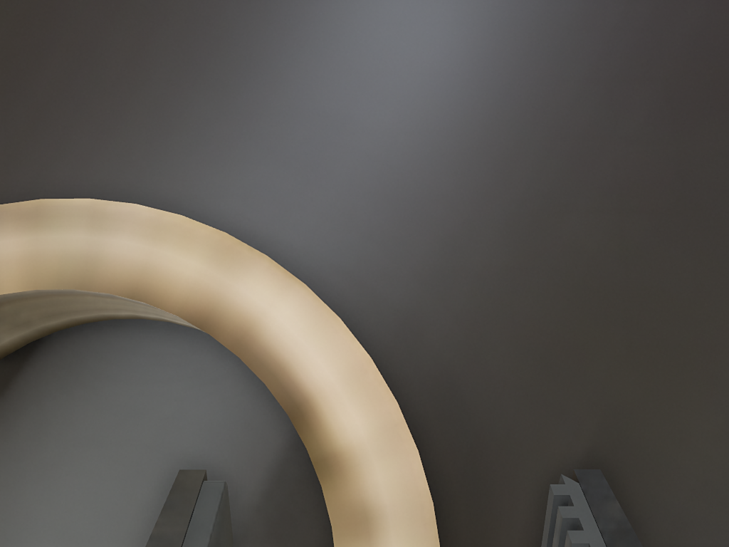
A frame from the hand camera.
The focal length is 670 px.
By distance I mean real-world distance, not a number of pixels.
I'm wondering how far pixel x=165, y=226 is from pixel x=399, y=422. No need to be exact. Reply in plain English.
Straight-line distance, pixel x=399, y=422 to pixel x=165, y=226: 4 cm.

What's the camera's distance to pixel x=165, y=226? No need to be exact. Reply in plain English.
The z-distance from the camera to pixel x=165, y=226 is 9 cm.

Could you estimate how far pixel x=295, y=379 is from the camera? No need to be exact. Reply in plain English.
The picture puts pixel x=295, y=379 at a depth of 9 cm.

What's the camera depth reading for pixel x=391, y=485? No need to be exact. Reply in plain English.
By my estimate, pixel x=391, y=485 is 8 cm from the camera.

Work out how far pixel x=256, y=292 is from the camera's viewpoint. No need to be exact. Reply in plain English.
The distance from the camera to pixel x=256, y=292 is 9 cm.

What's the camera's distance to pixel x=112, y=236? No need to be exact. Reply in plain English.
By my estimate, pixel x=112, y=236 is 9 cm from the camera.

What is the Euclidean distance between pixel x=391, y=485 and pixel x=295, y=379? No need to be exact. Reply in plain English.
The straight-line distance between pixel x=391, y=485 and pixel x=295, y=379 is 2 cm.

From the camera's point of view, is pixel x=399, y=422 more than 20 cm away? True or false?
False

